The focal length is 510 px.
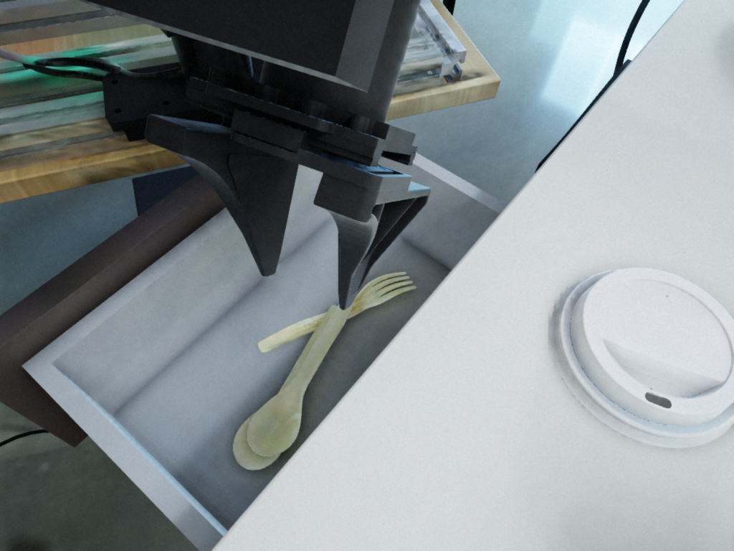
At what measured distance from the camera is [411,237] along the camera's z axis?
48.8cm

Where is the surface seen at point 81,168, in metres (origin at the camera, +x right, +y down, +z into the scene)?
(-0.265, -0.099, 0.473)

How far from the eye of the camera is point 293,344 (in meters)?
0.43

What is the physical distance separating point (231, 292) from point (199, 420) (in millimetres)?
106

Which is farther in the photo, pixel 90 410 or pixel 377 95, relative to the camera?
pixel 90 410

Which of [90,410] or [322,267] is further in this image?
[322,267]

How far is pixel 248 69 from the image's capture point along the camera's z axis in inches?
17.38

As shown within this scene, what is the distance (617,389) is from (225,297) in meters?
0.31

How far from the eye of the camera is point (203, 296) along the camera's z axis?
0.40m

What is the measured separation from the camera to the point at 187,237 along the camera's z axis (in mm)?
366

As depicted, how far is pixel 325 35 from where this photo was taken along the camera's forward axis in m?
0.12

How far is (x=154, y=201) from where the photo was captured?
1.21m

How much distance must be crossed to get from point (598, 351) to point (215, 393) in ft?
0.96

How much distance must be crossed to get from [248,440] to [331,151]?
0.26 metres

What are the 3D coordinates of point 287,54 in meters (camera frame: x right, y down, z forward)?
(-0.019, -0.054, 0.126)

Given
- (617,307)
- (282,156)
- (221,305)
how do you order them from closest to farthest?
(282,156) → (617,307) → (221,305)

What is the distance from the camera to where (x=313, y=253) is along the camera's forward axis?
484 millimetres
